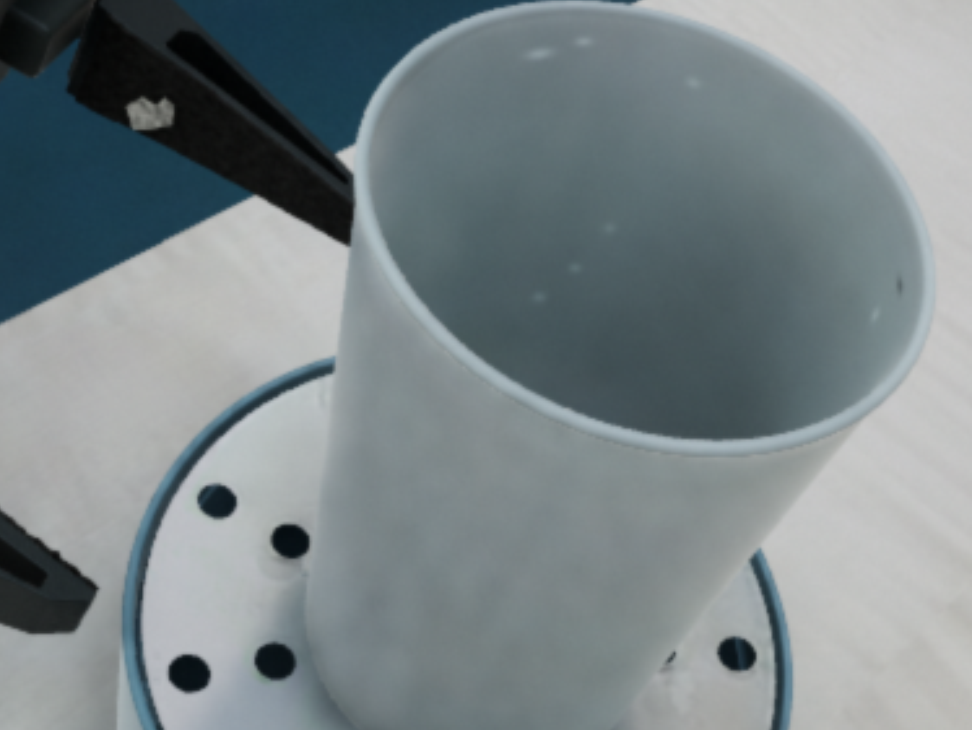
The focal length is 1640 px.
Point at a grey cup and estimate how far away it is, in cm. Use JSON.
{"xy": [487, 606], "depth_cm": 21.8}
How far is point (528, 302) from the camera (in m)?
0.27
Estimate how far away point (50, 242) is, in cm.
76.7
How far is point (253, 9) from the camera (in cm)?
89.8
